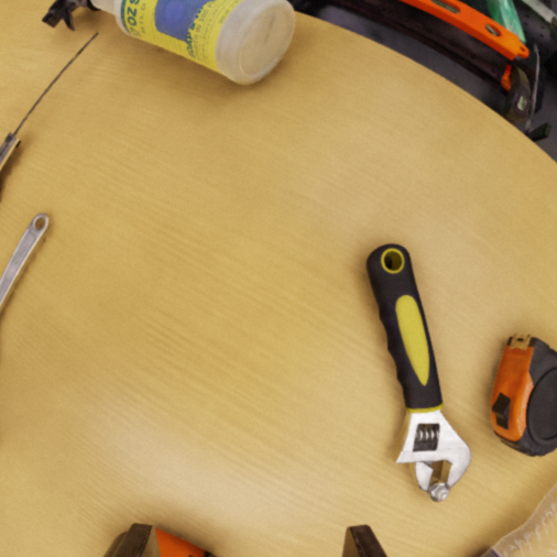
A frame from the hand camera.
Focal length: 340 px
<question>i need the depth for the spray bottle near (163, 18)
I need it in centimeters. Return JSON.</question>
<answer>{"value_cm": 17}</answer>
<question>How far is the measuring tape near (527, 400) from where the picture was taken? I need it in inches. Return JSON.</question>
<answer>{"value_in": 6}</answer>
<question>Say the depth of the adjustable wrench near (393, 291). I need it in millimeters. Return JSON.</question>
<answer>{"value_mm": 186}</answer>
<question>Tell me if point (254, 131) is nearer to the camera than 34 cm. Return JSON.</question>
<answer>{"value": true}</answer>
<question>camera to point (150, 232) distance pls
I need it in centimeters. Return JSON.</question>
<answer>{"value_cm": 21}</answer>
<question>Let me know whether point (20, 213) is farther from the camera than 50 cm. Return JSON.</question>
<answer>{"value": false}</answer>
